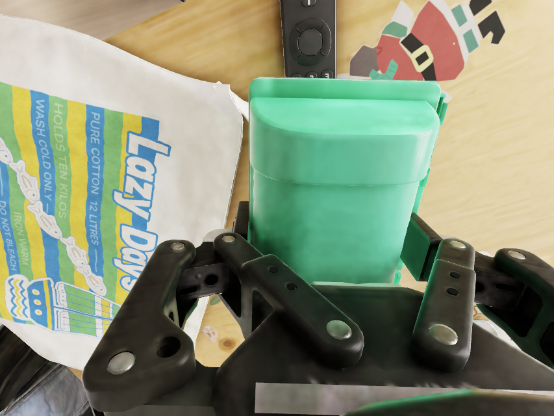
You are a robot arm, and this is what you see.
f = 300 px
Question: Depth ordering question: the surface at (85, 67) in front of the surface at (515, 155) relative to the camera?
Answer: Yes.

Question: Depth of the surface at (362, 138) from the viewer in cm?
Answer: Approximately 9.4 cm.

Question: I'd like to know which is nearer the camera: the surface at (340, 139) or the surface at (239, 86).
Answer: The surface at (340, 139) is closer.

